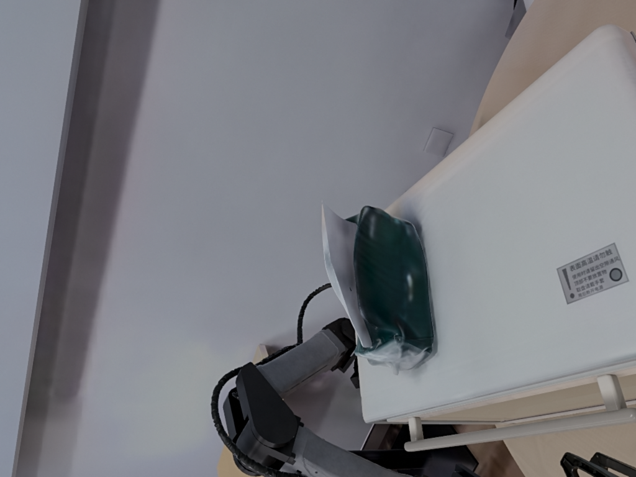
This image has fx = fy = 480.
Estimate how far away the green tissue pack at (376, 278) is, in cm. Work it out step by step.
True size ~ 17.8 cm
Endpoints: (369, 206), (386, 366)
Apparent size = sqrt((386 - 369)**2 + (366 - 206)**2) = 161 px
Depth = focal length * true size / apparent size = 480 * 17.8 / 161 = 53.1 cm
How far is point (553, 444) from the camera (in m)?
0.659
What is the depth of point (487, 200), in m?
0.465
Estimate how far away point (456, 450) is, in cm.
180.9
